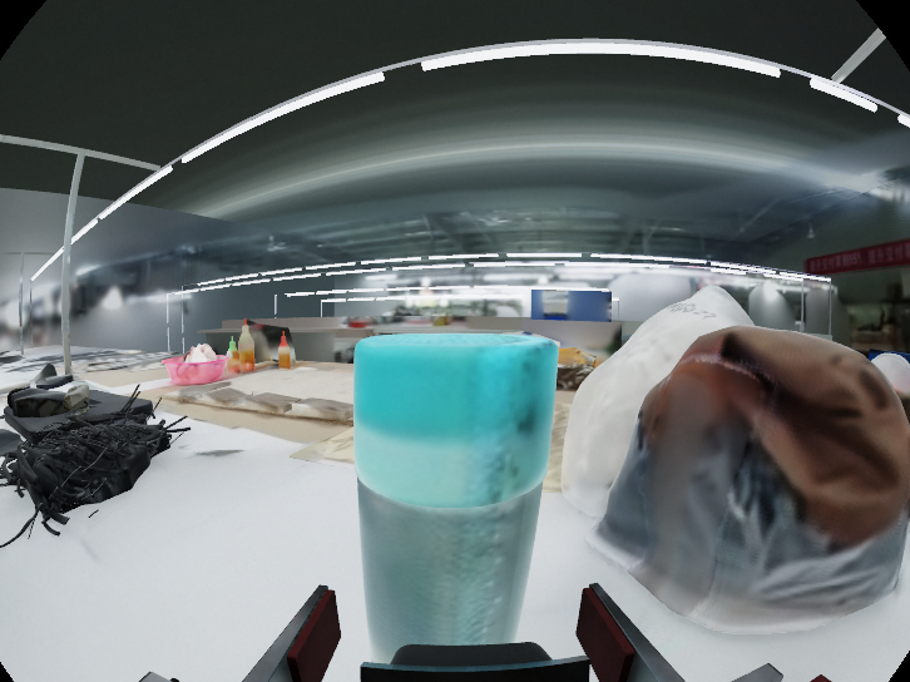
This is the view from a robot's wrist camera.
Question: Tell me how to nudge the arm so it's aiming right at the spot at pixel (794, 554).
[A] left 206mm; down 22mm [B] right 206mm; up 22mm [C] right 206mm; down 22mm [D] left 206mm; up 22mm
Answer: C

Question: With respect to the gripper, is the plastic bag at (760, 529) located on the left or on the right?
[A] left [B] right
Answer: B

Question: can u tell if the spot at pixel (761, 554) is left or right of gripper
[A] left [B] right
Answer: B

Question: Need the left-right offset of the spot at pixel (676, 534) wrt the fingertips.
[A] right 167mm [B] left 167mm
Answer: A

